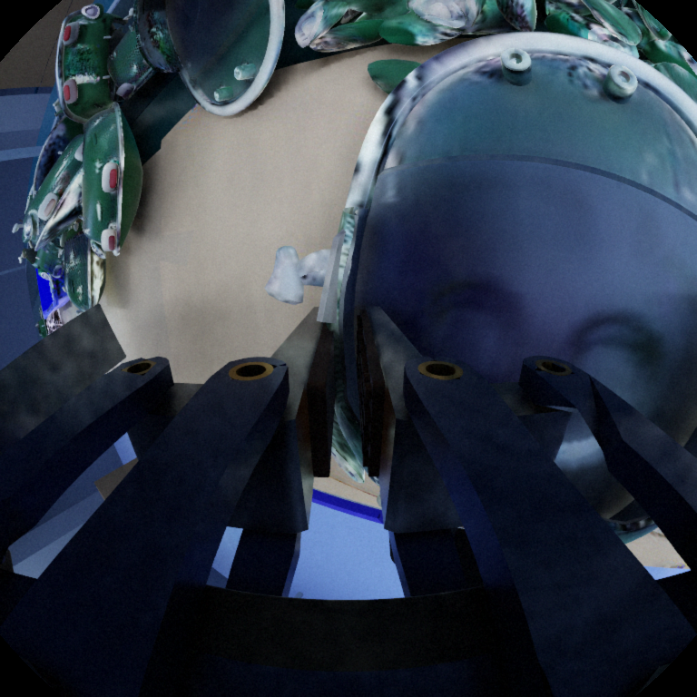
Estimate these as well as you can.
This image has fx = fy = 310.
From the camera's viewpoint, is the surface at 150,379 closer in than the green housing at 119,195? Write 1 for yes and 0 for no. 1
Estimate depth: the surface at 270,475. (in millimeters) Roughly 39 millimeters.
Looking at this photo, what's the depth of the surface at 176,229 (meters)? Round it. Roughly 0.22 meters.
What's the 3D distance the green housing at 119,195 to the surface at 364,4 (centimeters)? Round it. Looks like 21 centimeters.
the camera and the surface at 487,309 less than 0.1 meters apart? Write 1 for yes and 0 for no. 1
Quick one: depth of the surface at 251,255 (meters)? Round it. The depth is 0.18 meters.
